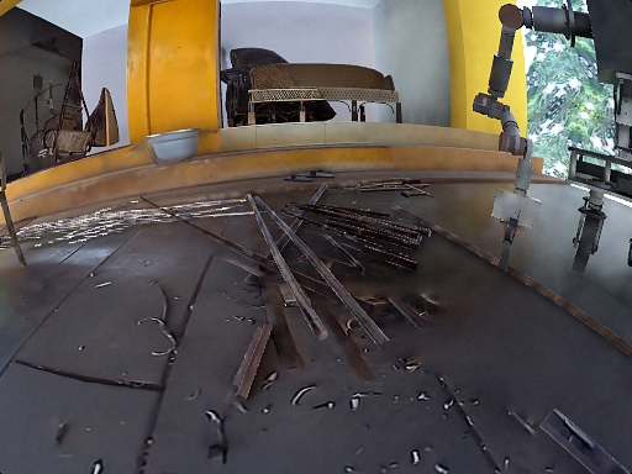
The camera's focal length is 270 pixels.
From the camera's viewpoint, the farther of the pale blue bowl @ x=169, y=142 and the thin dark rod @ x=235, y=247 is the pale blue bowl.
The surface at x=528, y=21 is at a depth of 47 cm.
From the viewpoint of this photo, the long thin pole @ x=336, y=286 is 54 cm away.
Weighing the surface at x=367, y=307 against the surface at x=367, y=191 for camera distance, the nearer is the surface at x=367, y=307.
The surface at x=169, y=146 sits 165 cm from the camera.
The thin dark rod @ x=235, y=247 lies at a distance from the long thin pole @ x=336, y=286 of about 40 cm.
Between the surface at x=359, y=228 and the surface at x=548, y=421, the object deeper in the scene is the surface at x=359, y=228.
